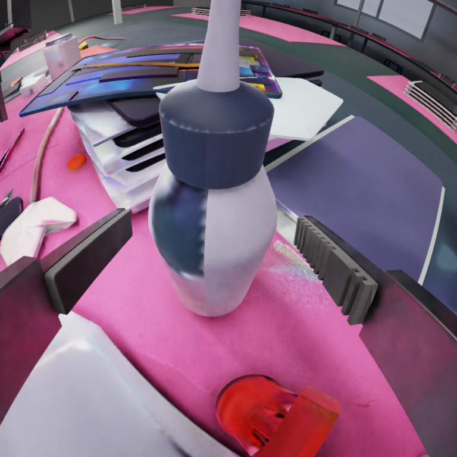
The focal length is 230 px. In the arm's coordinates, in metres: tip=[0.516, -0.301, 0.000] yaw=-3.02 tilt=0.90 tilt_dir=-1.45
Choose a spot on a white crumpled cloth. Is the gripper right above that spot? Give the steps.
White crumpled cloth: at (23, 240)
Spot straight below the gripper: (212, 284)
Offset right in the picture ≈ -0.166 m
Offset up in the picture ≈ 0.017 m
Picture right, in the arm's axes = (cos(yaw), sin(yaw)) = (cos(-3.02), sin(-3.02)) = (-0.993, -0.121)
Picture up, in the arm's axes = (-sin(yaw), cos(yaw)) = (0.121, -0.993)
Move = offset right · picture right + offset up · picture up = -0.166 · (-0.993, -0.121) + 0.017 · (0.121, -0.993) = (0.167, 0.003) m
New position = tip + move = (0.516, -0.301) + (0.167, 0.003) = (0.683, -0.298) m
Length of the move = √(0.167² + 0.003²) = 0.167 m
Lined up (within 0.02 m)? 0.167 ≥ 0.02, so no
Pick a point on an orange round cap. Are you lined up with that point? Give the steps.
Orange round cap: at (71, 166)
Spot straight below the gripper: (212, 284)
Offset right in the picture ≈ -0.158 m
Offset up in the picture ≈ 0.114 m
Picture right, in the arm's axes = (cos(yaw), sin(yaw)) = (cos(-3.02), sin(-3.02)) = (-0.993, -0.121)
Picture up, in the arm's axes = (-sin(yaw), cos(yaw)) = (0.121, -0.993)
Move = offset right · picture right + offset up · picture up = -0.158 · (-0.993, -0.121) + 0.114 · (0.121, -0.993) = (0.171, -0.094) m
New position = tip + move = (0.516, -0.301) + (0.171, -0.094) = (0.687, -0.395) m
Length of the move = √(0.171² + (-0.094)²) = 0.195 m
Lined up (within 0.02 m)? 0.195 ≥ 0.02, so no
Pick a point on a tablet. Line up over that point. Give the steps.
Tablet: at (105, 74)
Spot straight below the gripper: (212, 284)
Offset right in the picture ≈ -0.114 m
Offset up in the picture ≈ 0.162 m
Picture right, in the arm's axes = (cos(yaw), sin(yaw)) = (cos(-3.02), sin(-3.02)) = (-0.993, -0.121)
Picture up, in the arm's axes = (-sin(yaw), cos(yaw)) = (0.121, -0.993)
Move = offset right · picture right + offset up · picture up = -0.114 · (-0.993, -0.121) + 0.162 · (0.121, -0.993) = (0.133, -0.147) m
New position = tip + move = (0.516, -0.301) + (0.133, -0.147) = (0.649, -0.448) m
Length of the move = √(0.133² + (-0.147)²) = 0.198 m
Lined up before the move (within 0.02 m)? 0.198 ≥ 0.02, so no
